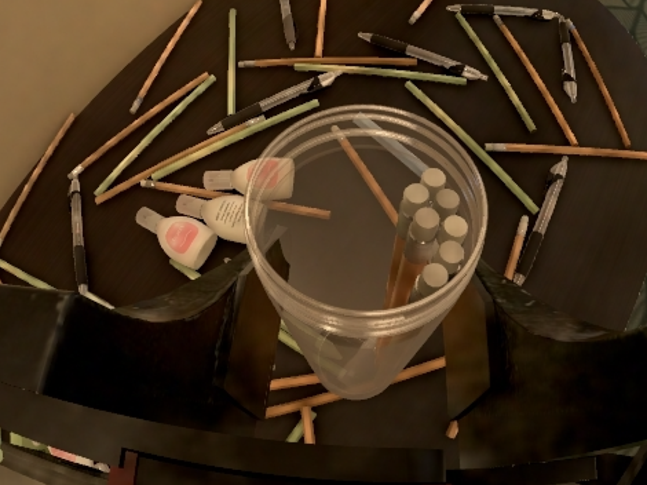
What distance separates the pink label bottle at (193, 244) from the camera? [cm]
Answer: 33.2 cm
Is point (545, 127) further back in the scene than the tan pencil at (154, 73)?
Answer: nope
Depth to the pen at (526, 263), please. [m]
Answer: 0.306 m
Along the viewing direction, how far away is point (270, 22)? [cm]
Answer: 44.8 cm
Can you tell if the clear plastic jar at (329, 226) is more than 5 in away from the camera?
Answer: yep
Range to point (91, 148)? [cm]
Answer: 41.2 cm
